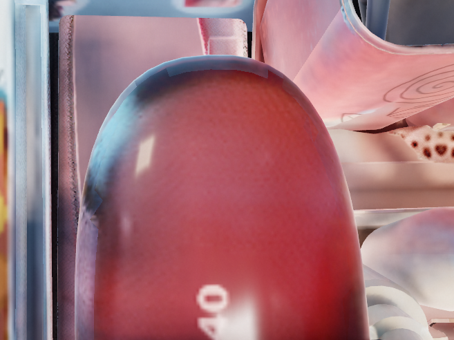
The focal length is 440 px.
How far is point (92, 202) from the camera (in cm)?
9.7
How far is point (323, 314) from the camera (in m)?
0.09
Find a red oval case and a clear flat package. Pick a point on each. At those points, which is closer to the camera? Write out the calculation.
Red oval case: at (217, 272), depth ≈ 8.9 cm
Clear flat package: at (43, 245), depth ≈ 18.1 cm
Compare the depths: 8.9 < 18.1
Closer to the camera: red oval case
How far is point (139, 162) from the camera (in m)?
0.09
